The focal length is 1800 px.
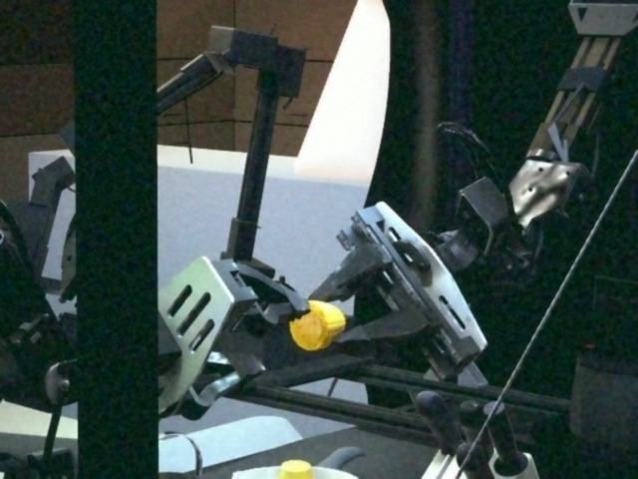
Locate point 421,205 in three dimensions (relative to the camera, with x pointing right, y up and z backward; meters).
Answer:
(0.121, 0.041, -2.124)

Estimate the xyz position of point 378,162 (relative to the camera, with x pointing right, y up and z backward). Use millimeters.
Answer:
(73, 95, -2211)

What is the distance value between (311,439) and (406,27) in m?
0.569

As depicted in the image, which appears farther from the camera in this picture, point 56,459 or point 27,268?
point 56,459

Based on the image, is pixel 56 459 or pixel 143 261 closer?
pixel 143 261

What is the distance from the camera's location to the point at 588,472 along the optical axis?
1.658m

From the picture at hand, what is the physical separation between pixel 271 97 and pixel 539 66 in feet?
1.004

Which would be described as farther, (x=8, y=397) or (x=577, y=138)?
(x=577, y=138)

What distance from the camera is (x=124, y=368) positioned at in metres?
0.596

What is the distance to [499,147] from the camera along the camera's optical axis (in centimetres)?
196.2

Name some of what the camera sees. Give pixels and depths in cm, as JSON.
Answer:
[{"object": "toy knife", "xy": [453, 439], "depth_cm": 126.4}, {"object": "yellow ribbed dome", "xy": [323, 314], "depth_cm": 135.0}, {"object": "toy sharpening steel", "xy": [513, 460], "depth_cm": 123.6}]

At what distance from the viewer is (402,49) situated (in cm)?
216.3

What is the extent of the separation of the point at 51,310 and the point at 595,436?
713 mm

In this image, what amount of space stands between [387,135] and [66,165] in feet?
1.443

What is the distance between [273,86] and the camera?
6.569ft

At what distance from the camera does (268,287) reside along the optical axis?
1.266 m

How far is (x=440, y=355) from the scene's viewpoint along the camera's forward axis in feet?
4.662

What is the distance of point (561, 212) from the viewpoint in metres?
1.514
